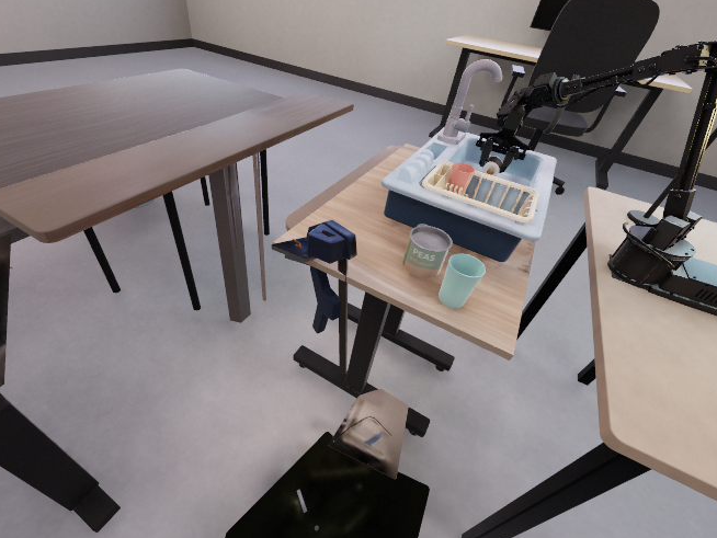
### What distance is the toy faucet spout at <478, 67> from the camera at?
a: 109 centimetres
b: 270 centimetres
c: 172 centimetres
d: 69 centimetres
d

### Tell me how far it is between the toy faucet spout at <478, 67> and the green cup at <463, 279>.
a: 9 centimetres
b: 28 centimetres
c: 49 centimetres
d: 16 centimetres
c

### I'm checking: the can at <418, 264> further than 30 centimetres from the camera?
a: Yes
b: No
a

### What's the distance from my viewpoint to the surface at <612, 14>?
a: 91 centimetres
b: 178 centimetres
b

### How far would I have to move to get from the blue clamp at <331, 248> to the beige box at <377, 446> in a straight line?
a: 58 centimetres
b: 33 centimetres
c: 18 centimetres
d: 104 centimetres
a

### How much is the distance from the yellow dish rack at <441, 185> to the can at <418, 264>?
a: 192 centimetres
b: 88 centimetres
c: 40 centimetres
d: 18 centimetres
d

